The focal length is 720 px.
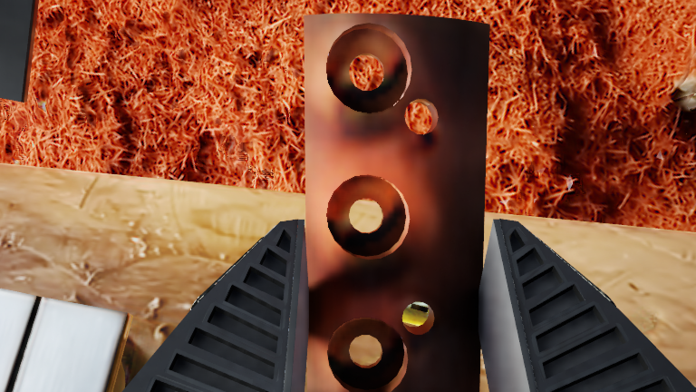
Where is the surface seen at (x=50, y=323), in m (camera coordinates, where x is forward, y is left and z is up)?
(0.307, 0.127, -0.054)

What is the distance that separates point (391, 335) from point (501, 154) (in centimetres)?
81.3

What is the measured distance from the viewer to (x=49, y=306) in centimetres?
30.9

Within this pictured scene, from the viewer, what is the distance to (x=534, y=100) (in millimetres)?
902

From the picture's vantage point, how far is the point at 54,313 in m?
0.308

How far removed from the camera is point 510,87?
0.888 m

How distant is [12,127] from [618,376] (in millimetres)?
1173

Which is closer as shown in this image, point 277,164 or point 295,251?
point 295,251

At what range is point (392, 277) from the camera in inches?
5.38

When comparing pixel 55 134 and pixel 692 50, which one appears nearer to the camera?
pixel 692 50

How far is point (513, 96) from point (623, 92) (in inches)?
7.03

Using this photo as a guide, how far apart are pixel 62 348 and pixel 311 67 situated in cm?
22.2

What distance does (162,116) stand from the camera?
3.285ft

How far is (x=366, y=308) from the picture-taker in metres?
0.138

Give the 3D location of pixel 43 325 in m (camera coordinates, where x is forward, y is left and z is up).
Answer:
(0.307, 0.130, -0.055)

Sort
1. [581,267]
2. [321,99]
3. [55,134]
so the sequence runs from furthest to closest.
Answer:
[55,134], [581,267], [321,99]

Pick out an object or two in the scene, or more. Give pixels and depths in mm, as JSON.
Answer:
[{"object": "copper-red metal plate", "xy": [346, 274], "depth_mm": 138}]

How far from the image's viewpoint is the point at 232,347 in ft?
0.362
